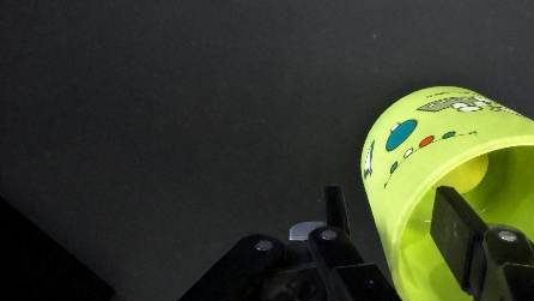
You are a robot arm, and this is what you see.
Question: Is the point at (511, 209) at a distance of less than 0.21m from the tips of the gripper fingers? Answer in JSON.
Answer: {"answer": true}

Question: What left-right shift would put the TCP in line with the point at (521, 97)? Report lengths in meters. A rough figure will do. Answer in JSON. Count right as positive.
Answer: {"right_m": 0.08}

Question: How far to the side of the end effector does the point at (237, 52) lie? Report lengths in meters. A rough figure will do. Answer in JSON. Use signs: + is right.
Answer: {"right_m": -0.07}

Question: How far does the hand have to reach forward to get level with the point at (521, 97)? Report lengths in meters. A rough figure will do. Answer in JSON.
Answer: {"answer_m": 0.07}

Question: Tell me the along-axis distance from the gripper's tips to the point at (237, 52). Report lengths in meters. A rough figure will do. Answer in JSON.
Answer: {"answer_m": 0.07}

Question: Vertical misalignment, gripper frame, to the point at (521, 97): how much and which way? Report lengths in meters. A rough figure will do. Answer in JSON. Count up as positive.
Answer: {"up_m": 0.03}

